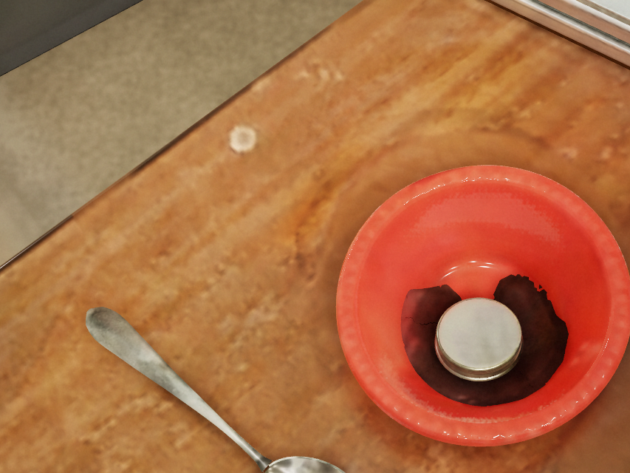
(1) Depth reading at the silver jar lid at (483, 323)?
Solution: Close to 76.3 cm.
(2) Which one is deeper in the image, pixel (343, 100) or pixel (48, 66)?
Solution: That's pixel (48, 66).
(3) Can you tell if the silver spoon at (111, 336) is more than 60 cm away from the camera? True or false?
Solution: True.
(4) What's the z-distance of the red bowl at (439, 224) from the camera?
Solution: 77.4 cm.
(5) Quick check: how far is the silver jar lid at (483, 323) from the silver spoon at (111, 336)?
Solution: It's about 19.7 cm.
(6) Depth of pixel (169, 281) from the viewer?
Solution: Roughly 80.5 cm from the viewpoint.
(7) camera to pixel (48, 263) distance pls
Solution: 81.4 cm, roughly.
